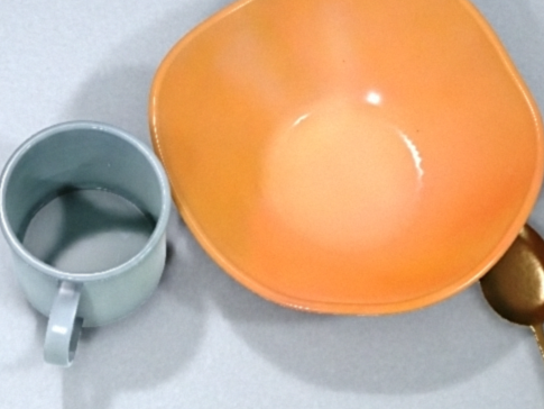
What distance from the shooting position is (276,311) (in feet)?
4.709

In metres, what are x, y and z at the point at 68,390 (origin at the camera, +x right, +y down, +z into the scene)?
(-0.107, 0.097, 1.418)

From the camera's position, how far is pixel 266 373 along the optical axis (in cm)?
142.3

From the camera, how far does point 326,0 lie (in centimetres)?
145.2

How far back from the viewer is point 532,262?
4.744 feet

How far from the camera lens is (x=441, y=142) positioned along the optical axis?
1.458 metres

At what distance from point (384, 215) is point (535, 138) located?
0.315 ft

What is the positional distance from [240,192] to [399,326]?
11.0 centimetres

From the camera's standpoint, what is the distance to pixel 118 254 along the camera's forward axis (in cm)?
144.0

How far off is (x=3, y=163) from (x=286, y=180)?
15.3cm

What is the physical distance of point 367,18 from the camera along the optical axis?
1.458 metres

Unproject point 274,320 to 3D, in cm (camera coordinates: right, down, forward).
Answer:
(0.1, 6.1, 143.3)

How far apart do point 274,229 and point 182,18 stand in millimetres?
139

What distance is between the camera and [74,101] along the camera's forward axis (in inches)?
58.16
